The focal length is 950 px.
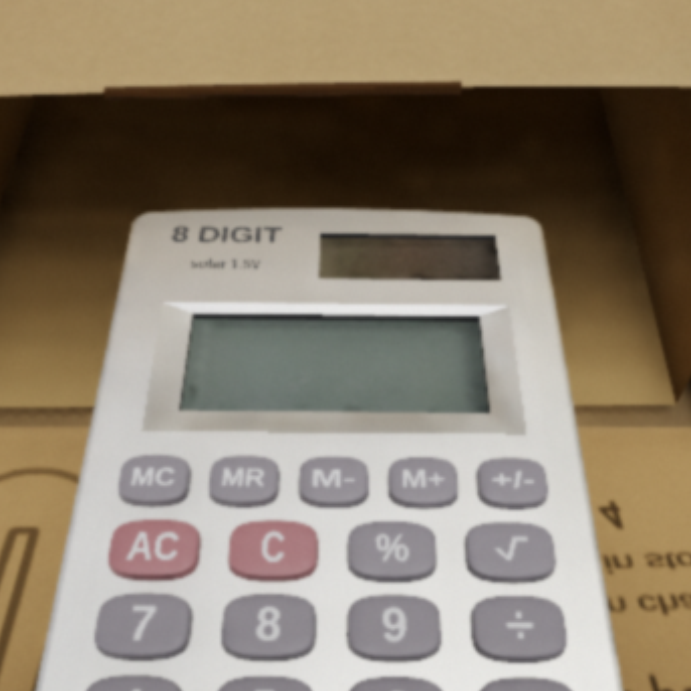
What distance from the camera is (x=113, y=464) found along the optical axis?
10.6cm

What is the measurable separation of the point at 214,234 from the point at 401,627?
5.6cm

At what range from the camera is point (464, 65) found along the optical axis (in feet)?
0.366

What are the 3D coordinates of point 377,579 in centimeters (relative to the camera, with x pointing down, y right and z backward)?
(2.3, 0.3, -9.8)

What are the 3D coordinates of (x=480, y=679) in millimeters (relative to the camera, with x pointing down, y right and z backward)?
(31, 13, -94)

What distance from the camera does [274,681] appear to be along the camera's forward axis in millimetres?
92

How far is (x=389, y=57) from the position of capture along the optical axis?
11.2 cm

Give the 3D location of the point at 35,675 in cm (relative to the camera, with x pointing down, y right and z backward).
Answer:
(4.8, -4.6, -14.9)

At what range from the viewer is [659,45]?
115 mm

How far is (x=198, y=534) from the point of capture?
0.100 metres

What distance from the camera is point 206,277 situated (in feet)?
0.397

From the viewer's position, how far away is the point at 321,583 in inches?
3.89

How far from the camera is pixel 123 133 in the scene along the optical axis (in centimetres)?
22.5
